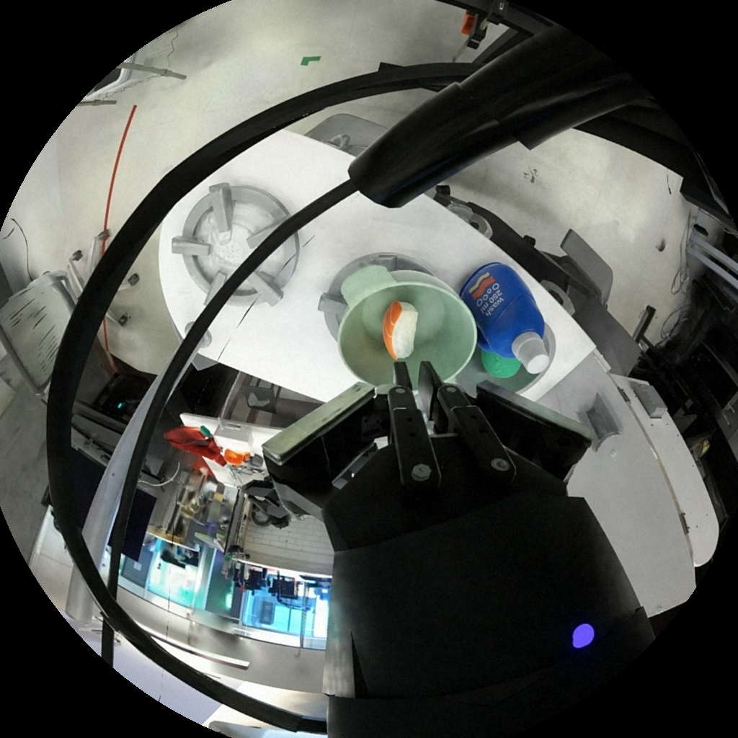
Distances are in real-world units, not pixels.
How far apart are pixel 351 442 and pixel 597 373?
392 millimetres

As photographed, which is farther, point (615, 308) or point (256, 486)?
point (615, 308)

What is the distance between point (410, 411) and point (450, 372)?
0.162 m

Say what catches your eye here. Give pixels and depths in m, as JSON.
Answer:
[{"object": "toy sushi", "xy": [404, 316], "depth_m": 0.230}, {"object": "blue bottle", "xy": [507, 311], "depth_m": 0.195}]

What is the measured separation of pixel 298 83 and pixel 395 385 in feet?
3.952

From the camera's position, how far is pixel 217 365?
1336 mm

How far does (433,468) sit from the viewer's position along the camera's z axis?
0.246ft

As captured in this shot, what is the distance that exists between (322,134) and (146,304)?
5.157ft

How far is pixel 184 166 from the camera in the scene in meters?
0.021

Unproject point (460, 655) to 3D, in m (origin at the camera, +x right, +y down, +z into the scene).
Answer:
(0.012, 0.038, 0.020)

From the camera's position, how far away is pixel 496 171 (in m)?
0.810

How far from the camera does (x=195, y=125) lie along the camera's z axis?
0.643 meters

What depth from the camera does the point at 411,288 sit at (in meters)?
0.236

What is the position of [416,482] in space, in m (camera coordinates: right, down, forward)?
(0.013, 0.032, 0.071)

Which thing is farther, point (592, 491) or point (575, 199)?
point (575, 199)

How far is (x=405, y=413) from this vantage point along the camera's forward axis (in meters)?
0.101

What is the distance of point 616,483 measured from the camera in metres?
0.218

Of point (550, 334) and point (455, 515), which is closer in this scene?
point (455, 515)
